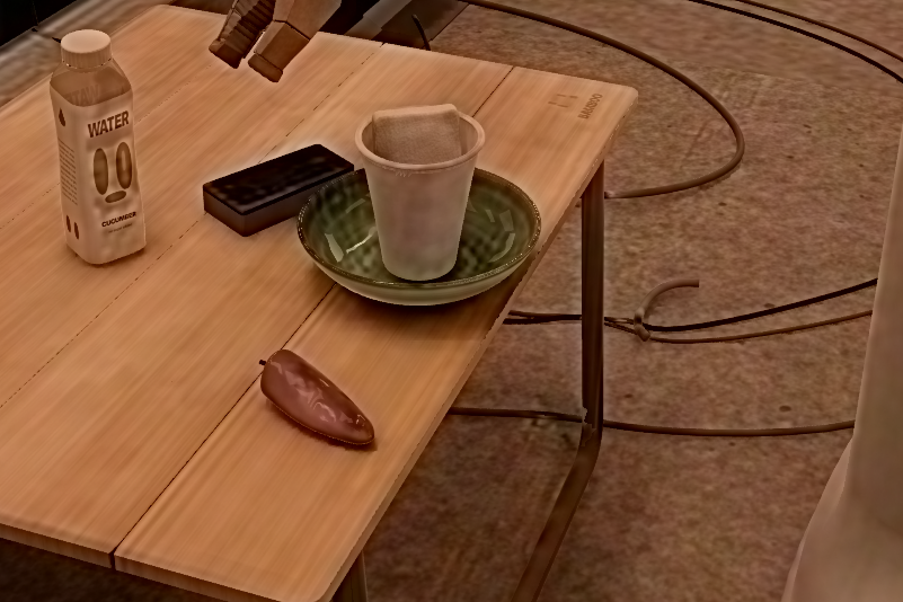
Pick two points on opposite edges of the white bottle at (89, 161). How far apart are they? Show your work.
Actual size ≈ 6.4 cm
Edges: (58, 164), (136, 157)
Size in pixels = sqrt((136 - 58)^2 + (164 - 157)^2) = 78 px
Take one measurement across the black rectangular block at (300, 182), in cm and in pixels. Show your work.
Actual size ≈ 13.7 cm
Edges: (211, 215), (352, 164)
Size in pixels = sqrt((352 - 211)^2 + (215 - 164)^2) = 150 px
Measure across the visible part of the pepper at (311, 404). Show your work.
Actual size ≈ 3.7 cm
Edges: (298, 422), (331, 381)
Size in pixels = sqrt((331 - 298)^2 + (422 - 381)^2) = 53 px
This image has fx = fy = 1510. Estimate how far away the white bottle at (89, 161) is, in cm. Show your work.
Depth = focal length * actual size / size in pixels = 1510 * 6.4 / 78 = 123.9 cm
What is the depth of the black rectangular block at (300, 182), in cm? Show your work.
Depth = focal length * actual size / size in pixels = 1510 * 13.7 / 150 = 137.9 cm
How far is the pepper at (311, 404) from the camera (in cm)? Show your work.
Depth = focal length * actual size / size in pixels = 1510 * 3.7 / 53 = 105.4 cm
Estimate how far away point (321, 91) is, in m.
1.593
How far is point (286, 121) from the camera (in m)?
1.531
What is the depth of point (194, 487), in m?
1.039
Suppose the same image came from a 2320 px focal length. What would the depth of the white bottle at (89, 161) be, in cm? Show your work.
Depth = focal length * actual size / size in pixels = 2320 * 6.4 / 78 = 190.4 cm
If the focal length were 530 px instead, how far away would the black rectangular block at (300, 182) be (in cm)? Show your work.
Depth = focal length * actual size / size in pixels = 530 * 13.7 / 150 = 48.4 cm
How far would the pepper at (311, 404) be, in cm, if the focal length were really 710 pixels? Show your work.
Depth = focal length * actual size / size in pixels = 710 * 3.7 / 53 = 49.6 cm
